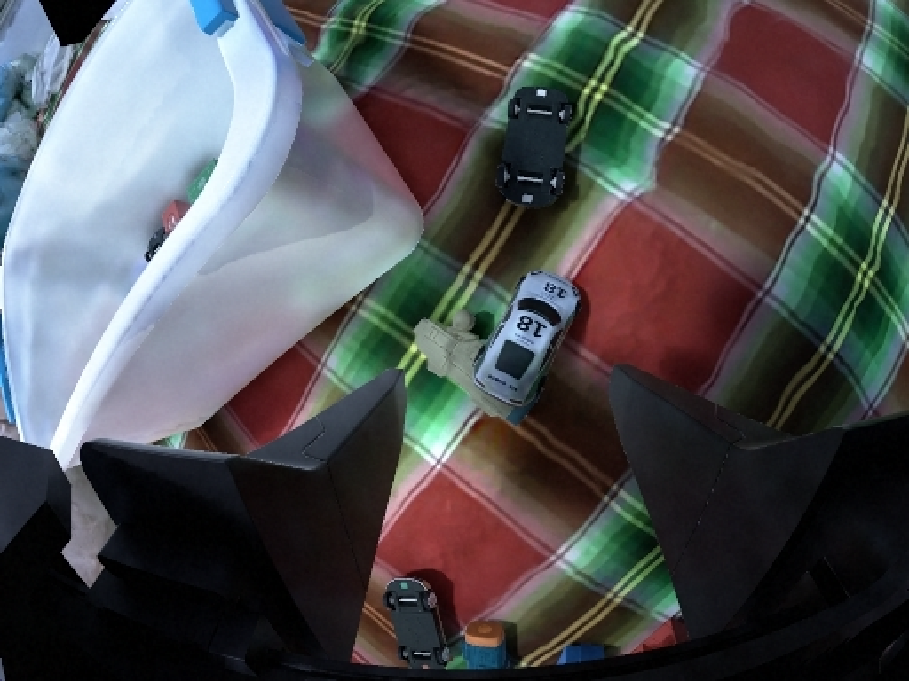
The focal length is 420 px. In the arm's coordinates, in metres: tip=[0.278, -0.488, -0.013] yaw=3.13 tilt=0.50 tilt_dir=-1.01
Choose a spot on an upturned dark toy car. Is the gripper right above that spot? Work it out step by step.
Upturned dark toy car: pixel (416, 612)
Where the gripper would land: (529, 373)
Gap right in the image ≈ -0.060 m
Gap up in the image ≈ -0.130 m
Image right, in the arm's axes = (cos(yaw), sin(yaw)) = (cos(3.13), sin(3.13)) = (-1.000, 0.012)
Image up, in the arm's axes = (-sin(yaw), cos(yaw)) = (-0.012, -1.000)
Move = gap right × image right + gap up × image up = -0.060 × (-1.000, 0.012) + (-0.130) × (-0.012, -1.000) = (0.062, 0.129) m
New position = tip + move = (0.278, -0.488) + (0.062, 0.129) = (0.340, -0.359) m
Distance to move = √(0.062² + 0.129²) = 0.143 m
Lined up (within 0.02 m)? 0.143 ≥ 0.02, so no
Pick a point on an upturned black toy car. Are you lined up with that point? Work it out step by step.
Upturned black toy car: pixel (533, 130)
Where the gripper would land: (529, 373)
Gap right in the image ≈ 0.004 m
Gap up in the image ≈ 0.102 m
Image right, in the arm's axes = (cos(yaw), sin(yaw)) = (cos(3.13), sin(3.13)) = (-1.000, 0.012)
Image up, in the arm's axes = (-sin(yaw), cos(yaw)) = (-0.012, -1.000)
Move = gap right × image right + gap up × image up = 0.004 × (-1.000, 0.012) + 0.102 × (-0.012, -1.000) = (-0.005, -0.102) m
New position = tip + move = (0.278, -0.488) + (-0.005, -0.102) = (0.273, -0.590) m
Distance to move = √((-0.005)² + (-0.102)²) = 0.102 m
Lined up (within 0.02 m)? 0.102 ≥ 0.02, so no
